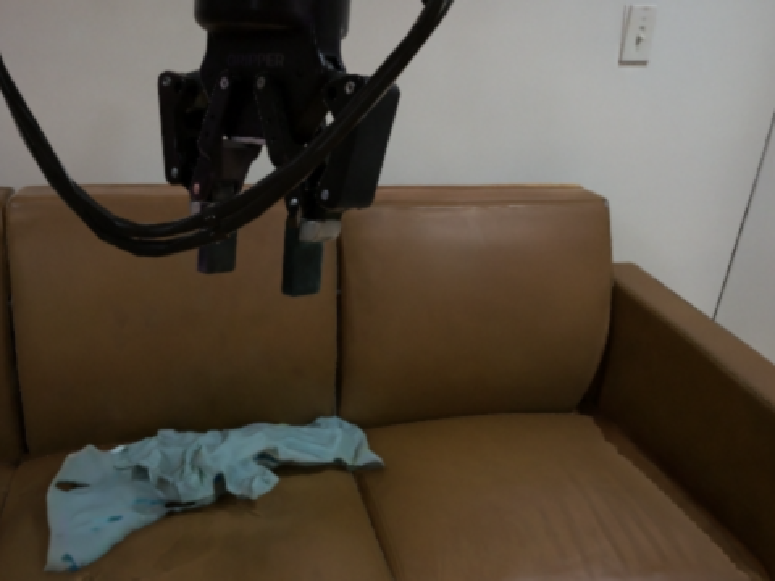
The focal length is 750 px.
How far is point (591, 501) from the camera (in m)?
1.247
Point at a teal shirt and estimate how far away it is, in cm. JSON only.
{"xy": [84, 536], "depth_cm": 109.7}
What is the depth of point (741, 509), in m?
1.213
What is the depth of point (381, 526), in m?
1.214
